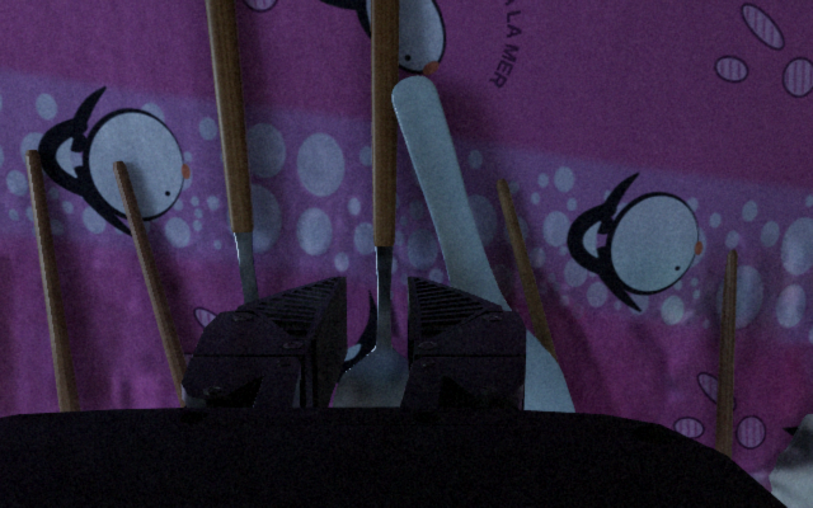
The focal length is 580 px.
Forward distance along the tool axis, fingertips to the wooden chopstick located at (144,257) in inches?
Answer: 0.8 inches along the approach axis.
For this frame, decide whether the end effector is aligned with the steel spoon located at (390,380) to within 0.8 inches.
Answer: nope
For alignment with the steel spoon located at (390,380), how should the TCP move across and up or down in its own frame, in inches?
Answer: Shift 0.1 inches right and 1.4 inches down.
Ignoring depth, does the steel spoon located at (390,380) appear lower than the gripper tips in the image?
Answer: Yep.
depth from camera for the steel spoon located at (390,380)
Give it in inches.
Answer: 9.1 inches from the camera.
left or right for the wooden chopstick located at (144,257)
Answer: Confirmed: left.
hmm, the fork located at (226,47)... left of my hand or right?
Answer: I'd say left.
